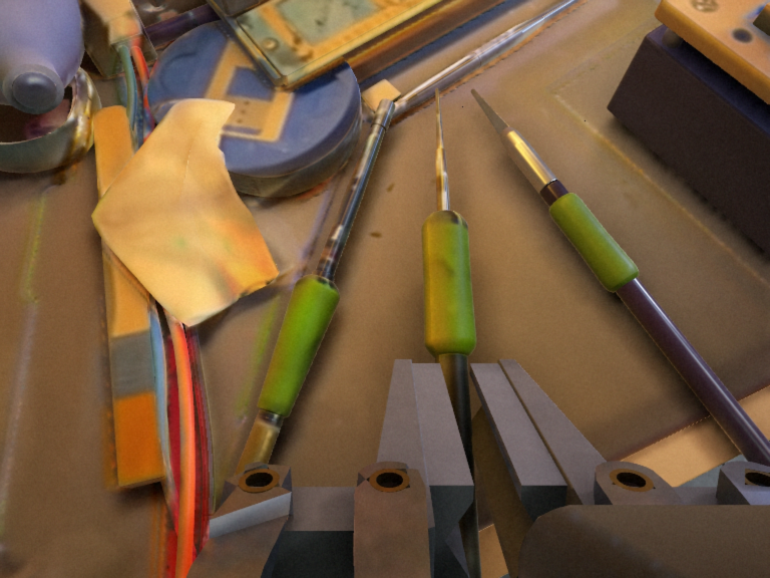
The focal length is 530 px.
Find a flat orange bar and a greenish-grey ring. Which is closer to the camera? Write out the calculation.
Flat orange bar: at (123, 343), depth ≈ 16.0 cm
Greenish-grey ring: at (27, 161), depth ≈ 18.5 cm
Compare the depths: 16.0 < 18.5
Answer: flat orange bar
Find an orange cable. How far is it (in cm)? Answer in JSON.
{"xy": [186, 510], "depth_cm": 13.4}
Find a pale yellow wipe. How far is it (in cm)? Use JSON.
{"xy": [206, 242], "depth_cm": 16.6}
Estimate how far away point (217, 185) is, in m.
0.17
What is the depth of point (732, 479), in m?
0.08
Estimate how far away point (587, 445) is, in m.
0.10
